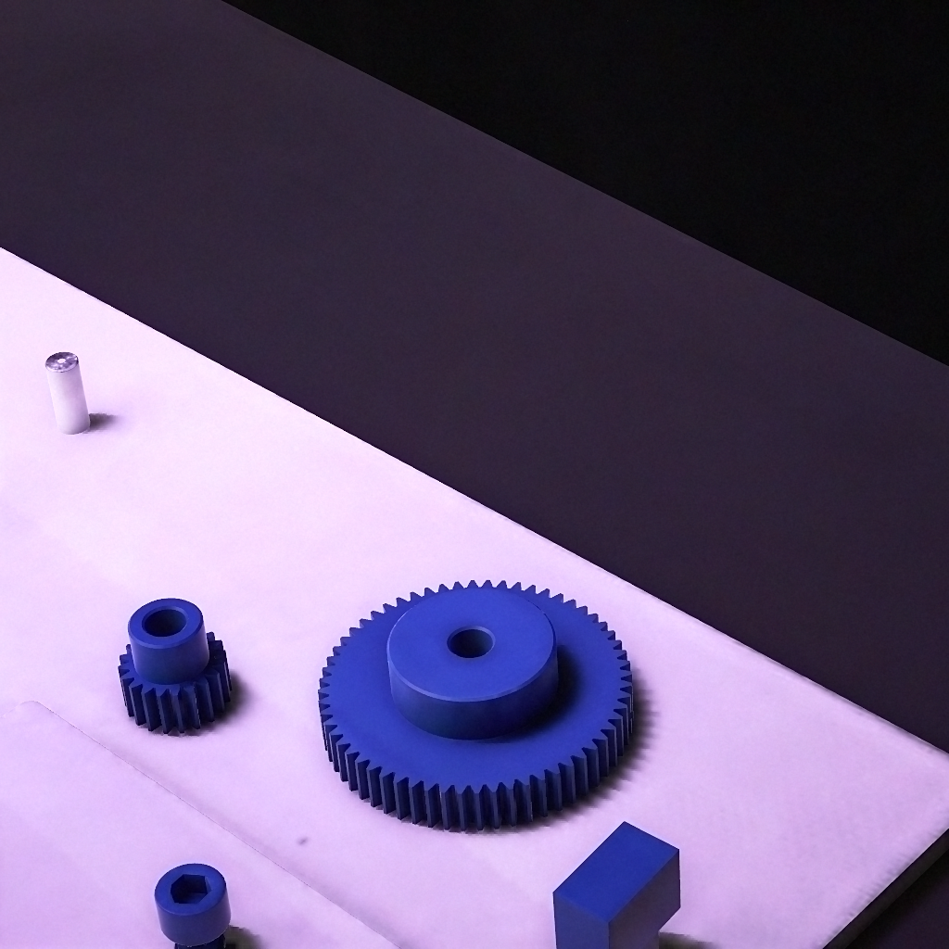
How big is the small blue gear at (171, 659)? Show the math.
Actual span ≈ 2.7 cm
Edge pixels: (159, 598), (185, 729)
Span in pixels = √((185 - 159)² + (729 - 598)²) = 134 px
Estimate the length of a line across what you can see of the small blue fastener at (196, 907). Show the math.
Actual span ≈ 1.2 cm
Edge pixels: (157, 914), (228, 902)
Span in pixels = √((228 - 157)² + (914 - 902)²) = 72 px
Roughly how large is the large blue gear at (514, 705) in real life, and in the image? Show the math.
Actual span ≈ 6.2 cm
Edge pixels: (318, 705), (632, 705)
Span in pixels = 632 - 318 = 314 px
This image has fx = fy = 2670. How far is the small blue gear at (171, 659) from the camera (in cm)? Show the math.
Distance from the camera = focal length × actual span / span in pixels = 2670 × 2.7 / 134 = 53.8 cm
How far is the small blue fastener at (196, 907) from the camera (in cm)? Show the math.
Distance from the camera = focal length × actual span / span in pixels = 2670 × 1.2 / 72 = 44.5 cm
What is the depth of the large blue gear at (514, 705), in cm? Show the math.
Distance from the camera = focal length × actual span / span in pixels = 2670 × 6.2 / 314 = 52.7 cm
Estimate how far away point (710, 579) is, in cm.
57.5
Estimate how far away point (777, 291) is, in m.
0.660
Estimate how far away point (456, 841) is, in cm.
50.8
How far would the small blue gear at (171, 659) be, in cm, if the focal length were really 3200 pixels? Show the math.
Distance from the camera = focal length × actual span / span in pixels = 3200 × 2.7 / 134 = 64.5 cm
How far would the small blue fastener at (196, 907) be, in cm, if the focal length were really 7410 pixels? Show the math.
Distance from the camera = focal length × actual span / span in pixels = 7410 × 1.2 / 72 = 123.5 cm
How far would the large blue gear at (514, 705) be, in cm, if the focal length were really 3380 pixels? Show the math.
Distance from the camera = focal length × actual span / span in pixels = 3380 × 6.2 / 314 = 66.7 cm
